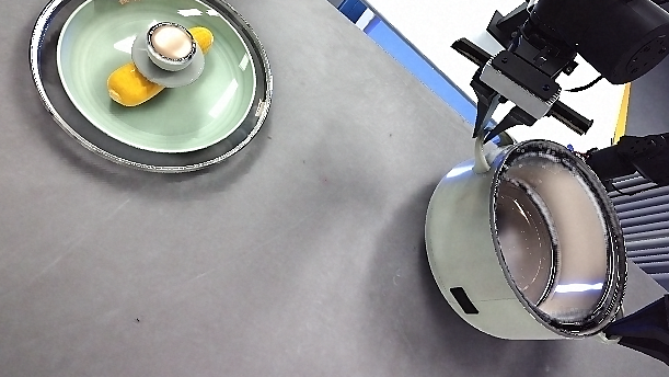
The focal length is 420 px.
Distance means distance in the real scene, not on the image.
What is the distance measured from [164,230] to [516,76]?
1.213 feet

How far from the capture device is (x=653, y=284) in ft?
2.654

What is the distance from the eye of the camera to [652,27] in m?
0.298

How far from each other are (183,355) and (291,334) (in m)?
0.112

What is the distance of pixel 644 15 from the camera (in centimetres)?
30.4

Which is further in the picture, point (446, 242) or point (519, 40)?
point (446, 242)

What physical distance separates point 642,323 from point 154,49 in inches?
24.57

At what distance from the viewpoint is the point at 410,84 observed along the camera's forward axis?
2.113 feet

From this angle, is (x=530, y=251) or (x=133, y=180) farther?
(x=530, y=251)

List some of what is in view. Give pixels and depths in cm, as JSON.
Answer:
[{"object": "green steamer", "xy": [507, 270], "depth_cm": 43.3}]

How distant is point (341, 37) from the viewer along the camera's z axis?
60.5cm

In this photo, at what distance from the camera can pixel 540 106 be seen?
352 millimetres

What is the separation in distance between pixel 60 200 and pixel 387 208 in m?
0.369

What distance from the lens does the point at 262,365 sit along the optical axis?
0.447 m

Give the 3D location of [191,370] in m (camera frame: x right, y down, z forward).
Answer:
(-0.139, 0.177, 0.417)

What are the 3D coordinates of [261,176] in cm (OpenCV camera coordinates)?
(-8.6, -1.4, 49.7)

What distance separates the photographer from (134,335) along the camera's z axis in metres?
0.403

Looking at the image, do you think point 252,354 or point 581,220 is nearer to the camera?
point 252,354
